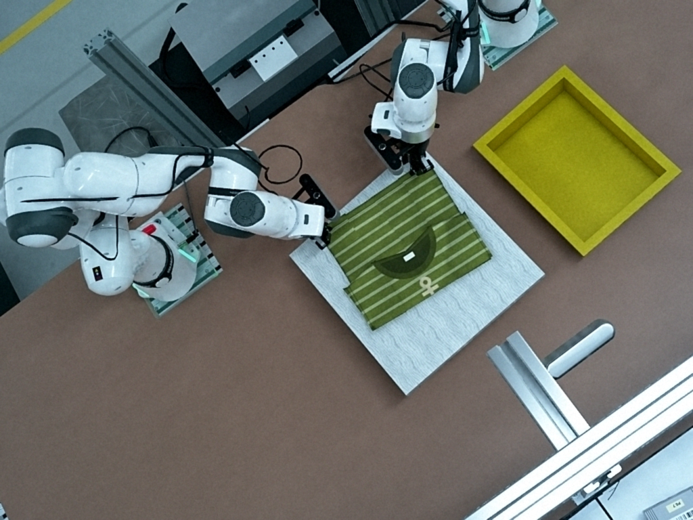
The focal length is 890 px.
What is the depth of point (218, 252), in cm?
224.4
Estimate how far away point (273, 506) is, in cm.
204.3
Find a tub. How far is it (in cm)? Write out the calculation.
Location: (575, 152)
Endpoints: (521, 102), (633, 214)
Span in pixels = sqrt((633 - 521)^2 + (214 - 102)^2) = 158 px
Real span: about 36.6 cm
Distance from the camera = focal length * real span / span in pixels = 890 * 36.6 / 158 = 206.2 cm
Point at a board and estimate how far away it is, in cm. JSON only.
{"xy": [501, 282], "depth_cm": 194.0}
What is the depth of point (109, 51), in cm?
208.8
